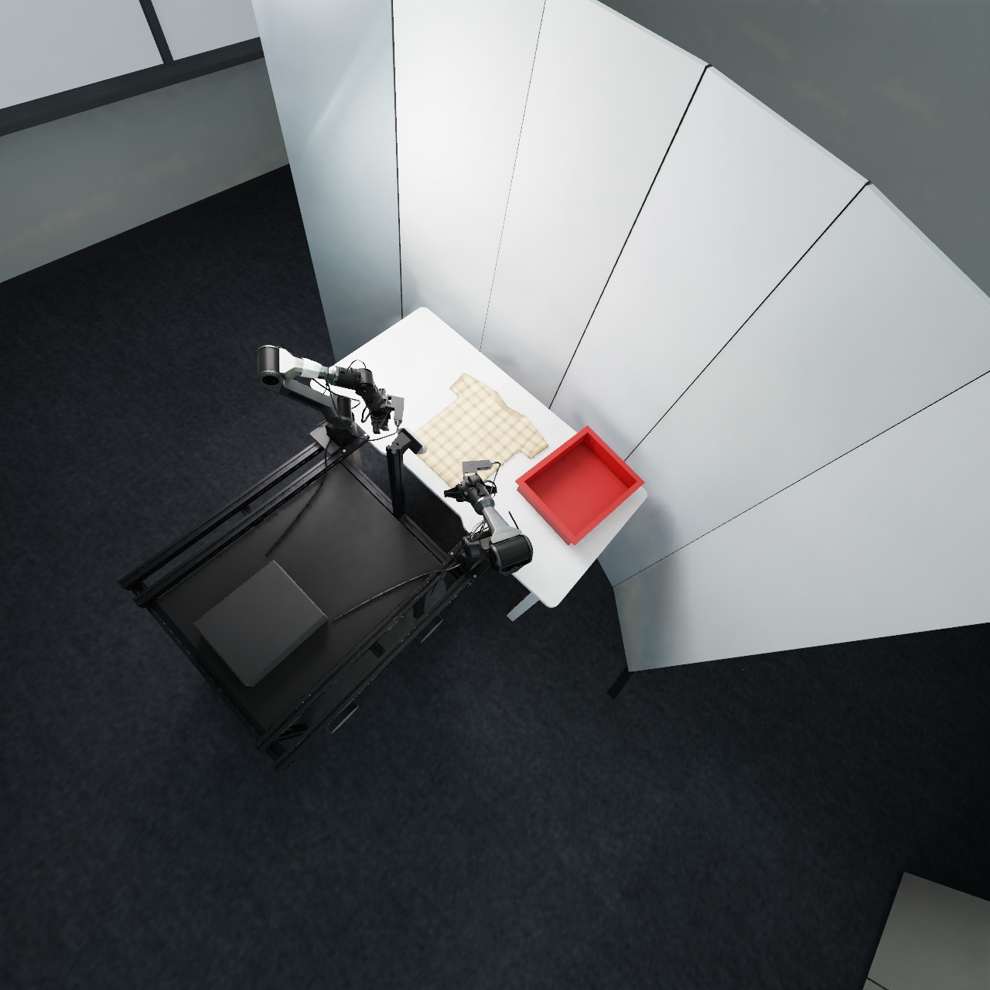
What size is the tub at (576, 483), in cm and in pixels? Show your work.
Physical size ~ 29.7 cm
Edge pixels: (551, 453), (607, 515)
Size in the image = sqrt((607 - 551)**2 + (515 - 453)**2) = 84 px
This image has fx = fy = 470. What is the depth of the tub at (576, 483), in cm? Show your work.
Depth = focal length * physical size / size in the image = 470 * 29.7 / 84 = 166.2 cm
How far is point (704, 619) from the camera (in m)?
1.639
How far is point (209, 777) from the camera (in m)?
1.825
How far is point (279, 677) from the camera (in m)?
1.324
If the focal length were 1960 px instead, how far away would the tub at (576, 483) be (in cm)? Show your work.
Depth = focal length * physical size / size in the image = 1960 * 29.7 / 84 = 693.0 cm
